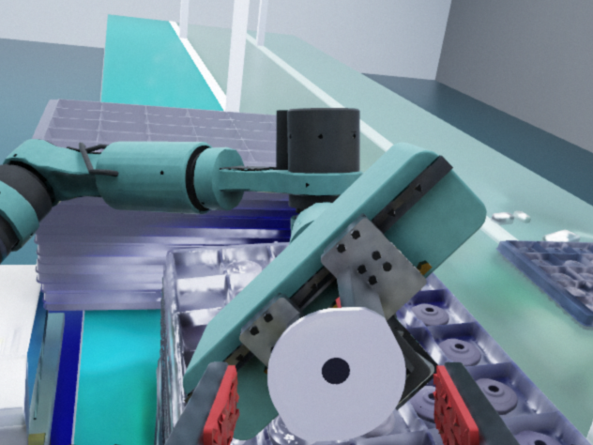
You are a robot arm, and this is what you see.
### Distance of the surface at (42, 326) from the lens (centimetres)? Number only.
95.5

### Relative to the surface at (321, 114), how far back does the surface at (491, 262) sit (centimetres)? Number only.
79.8

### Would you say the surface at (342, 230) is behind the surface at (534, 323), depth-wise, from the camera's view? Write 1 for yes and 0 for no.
0

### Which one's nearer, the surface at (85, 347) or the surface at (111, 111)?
surface at (85, 347)

